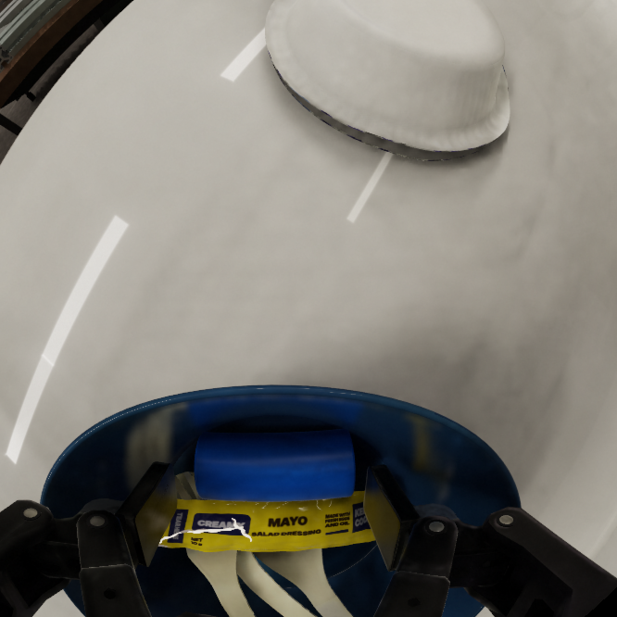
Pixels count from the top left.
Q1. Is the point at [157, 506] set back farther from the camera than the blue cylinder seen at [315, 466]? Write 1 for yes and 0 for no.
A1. 0

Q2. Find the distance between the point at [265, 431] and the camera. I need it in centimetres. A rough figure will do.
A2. 14 centimetres

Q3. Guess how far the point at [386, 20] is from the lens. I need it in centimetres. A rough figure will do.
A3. 10 centimetres

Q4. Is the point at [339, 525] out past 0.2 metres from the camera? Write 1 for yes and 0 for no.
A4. 0

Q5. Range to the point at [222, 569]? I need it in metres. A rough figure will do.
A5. 0.11 metres

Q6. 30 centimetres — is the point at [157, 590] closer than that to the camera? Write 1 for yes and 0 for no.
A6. 1

